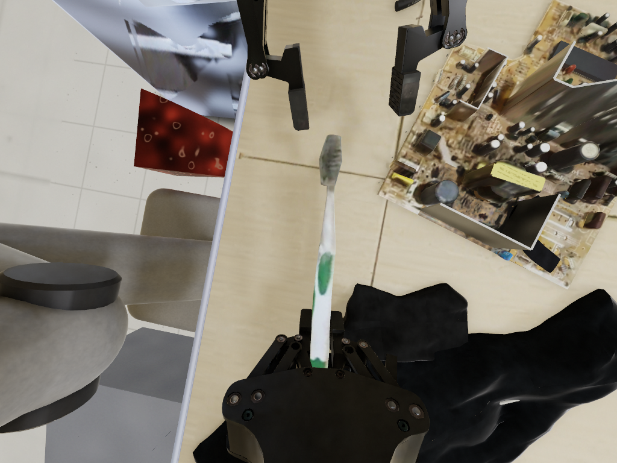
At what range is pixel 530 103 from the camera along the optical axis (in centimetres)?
21.2

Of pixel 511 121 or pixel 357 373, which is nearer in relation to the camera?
pixel 357 373

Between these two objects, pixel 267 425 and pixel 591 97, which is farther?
pixel 591 97

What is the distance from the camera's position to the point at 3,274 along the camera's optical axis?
0.241 metres

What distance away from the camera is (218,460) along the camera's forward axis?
0.245 meters

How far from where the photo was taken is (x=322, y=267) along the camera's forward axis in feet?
0.538

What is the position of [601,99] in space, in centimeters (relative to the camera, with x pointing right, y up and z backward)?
(22.2, 10.0, -18.2)

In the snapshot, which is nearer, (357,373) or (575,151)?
(357,373)

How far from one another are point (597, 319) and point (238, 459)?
36.8 cm

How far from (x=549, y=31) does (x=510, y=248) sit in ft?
0.736

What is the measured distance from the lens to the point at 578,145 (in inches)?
8.34

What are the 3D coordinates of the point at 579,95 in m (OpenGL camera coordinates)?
(0.211, 0.106, -0.186)

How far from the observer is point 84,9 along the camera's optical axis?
0.592m

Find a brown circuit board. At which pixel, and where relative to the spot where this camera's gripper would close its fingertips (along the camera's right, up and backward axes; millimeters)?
[504, 141], offset (188, 154, -69)

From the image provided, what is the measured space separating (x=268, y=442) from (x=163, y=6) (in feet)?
2.707

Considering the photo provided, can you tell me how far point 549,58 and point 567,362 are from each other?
0.951 ft

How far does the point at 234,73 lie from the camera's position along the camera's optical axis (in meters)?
0.768

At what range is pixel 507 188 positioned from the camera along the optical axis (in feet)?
0.695
